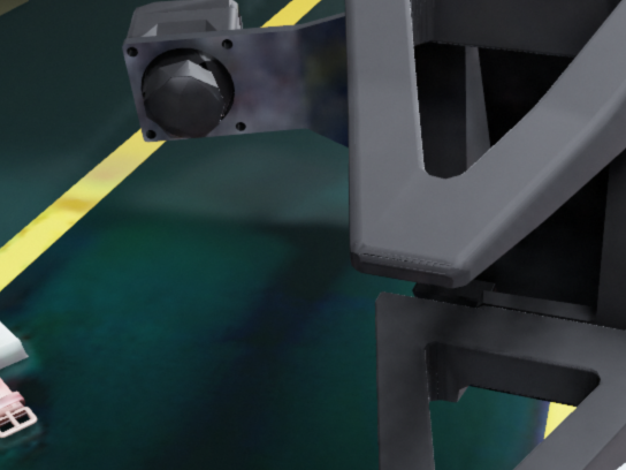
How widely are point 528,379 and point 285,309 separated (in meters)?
0.463

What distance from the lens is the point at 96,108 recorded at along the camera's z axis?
1003 millimetres

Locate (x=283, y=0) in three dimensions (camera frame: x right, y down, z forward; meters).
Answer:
(-0.036, -0.301, 1.307)

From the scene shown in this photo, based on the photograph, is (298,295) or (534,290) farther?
(298,295)

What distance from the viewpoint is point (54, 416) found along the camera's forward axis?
58.1 centimetres

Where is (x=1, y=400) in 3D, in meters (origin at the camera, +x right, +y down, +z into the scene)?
(-0.169, 0.091, 0.571)

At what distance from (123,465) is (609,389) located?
394 mm

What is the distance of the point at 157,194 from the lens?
2.711 ft

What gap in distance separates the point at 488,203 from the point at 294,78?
0.120 meters

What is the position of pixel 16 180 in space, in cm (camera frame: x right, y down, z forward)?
(-24.4, -4.5, 86.8)

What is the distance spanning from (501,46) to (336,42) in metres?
0.069

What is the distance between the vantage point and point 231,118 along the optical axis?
240 millimetres

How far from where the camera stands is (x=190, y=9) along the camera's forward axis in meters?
0.242

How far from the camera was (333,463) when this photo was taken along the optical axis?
52.5cm

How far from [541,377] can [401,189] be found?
8.9cm

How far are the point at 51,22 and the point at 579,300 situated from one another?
1141 millimetres

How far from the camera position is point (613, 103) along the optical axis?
13.1 centimetres

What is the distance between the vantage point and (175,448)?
0.547m

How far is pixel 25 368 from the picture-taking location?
0.625 metres
